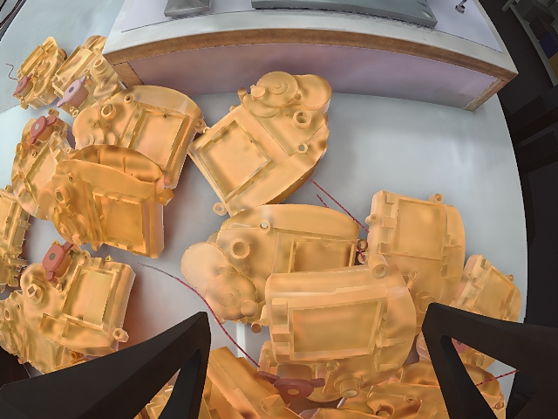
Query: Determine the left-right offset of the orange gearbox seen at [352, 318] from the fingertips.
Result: right by 1.5 cm
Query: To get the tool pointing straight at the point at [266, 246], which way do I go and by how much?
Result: left by 2.4 cm, up by 0.7 cm
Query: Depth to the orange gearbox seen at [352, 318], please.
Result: 10.8 cm
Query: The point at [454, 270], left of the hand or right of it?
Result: right
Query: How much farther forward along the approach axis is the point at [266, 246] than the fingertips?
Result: 6.1 cm
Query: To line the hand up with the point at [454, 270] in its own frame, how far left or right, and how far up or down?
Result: right by 10.0 cm, down by 1.1 cm
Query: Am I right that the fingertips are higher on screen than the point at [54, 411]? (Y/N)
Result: Y
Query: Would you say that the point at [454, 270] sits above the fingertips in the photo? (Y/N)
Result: Y
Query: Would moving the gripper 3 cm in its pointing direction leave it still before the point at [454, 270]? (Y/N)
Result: Y
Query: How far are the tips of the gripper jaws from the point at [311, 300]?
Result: 1.3 cm
